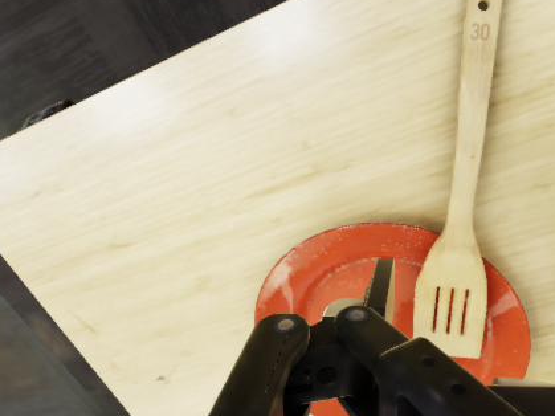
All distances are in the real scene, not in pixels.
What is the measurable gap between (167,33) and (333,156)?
1.03m

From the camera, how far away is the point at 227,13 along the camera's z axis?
3.641 ft

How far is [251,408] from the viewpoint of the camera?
0.280 ft

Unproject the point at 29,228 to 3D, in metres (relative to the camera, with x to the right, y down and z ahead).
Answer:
(-0.226, 0.015, 0.492)

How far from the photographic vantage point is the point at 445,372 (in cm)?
7.8

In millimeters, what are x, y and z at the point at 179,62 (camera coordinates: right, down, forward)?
(-69, -120, 348)

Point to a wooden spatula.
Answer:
[448,272]

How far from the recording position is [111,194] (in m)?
0.43

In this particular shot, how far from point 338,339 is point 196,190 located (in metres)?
0.30

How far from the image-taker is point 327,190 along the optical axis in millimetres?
347

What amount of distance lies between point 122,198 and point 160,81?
12.6 cm

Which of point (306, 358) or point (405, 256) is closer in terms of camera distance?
point (306, 358)

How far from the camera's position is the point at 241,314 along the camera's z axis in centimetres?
44.7

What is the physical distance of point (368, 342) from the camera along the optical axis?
97mm

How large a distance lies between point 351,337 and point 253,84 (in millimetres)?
268

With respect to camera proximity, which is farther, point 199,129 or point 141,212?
point 141,212

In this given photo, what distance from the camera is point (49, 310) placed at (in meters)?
0.54

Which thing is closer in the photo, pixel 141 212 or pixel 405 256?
pixel 405 256
